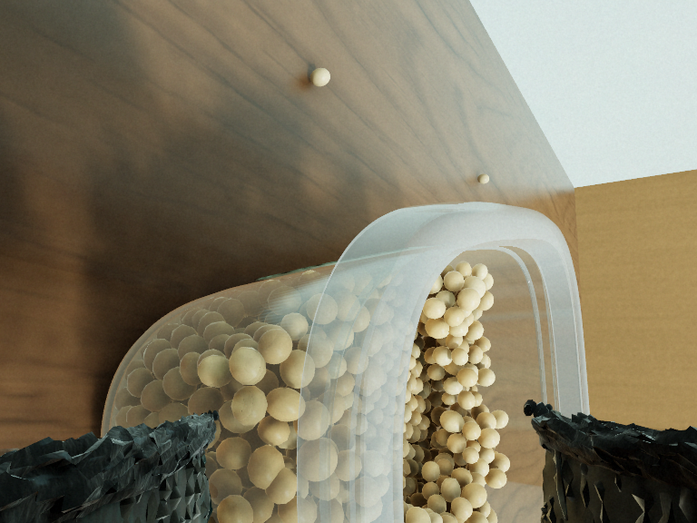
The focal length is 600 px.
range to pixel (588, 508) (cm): 7
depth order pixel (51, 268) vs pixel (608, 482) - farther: pixel (51, 268)
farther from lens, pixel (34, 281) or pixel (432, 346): pixel (432, 346)
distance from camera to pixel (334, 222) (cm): 21
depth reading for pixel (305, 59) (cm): 20
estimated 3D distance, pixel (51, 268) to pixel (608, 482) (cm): 10
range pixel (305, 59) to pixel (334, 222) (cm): 6
